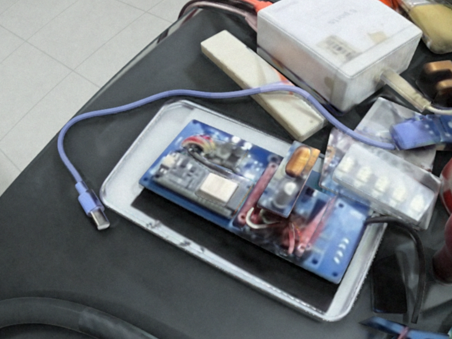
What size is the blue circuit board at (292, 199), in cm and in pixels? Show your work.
Physical span ≈ 13.3 cm
Edges: (173, 140), (362, 234)
Span in the image = √((362 - 173)² + (234 - 140)²) = 211 px
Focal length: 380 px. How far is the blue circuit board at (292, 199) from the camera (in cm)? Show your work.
Distance = focal length × physical span / span in the image = 380 × 13.3 / 211 = 24.0 cm
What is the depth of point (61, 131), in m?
0.252
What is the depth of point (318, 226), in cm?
21.7
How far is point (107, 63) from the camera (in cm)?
127.6
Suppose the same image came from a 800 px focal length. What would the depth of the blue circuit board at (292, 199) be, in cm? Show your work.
Distance = focal length × physical span / span in the image = 800 × 13.3 / 211 = 50.4 cm
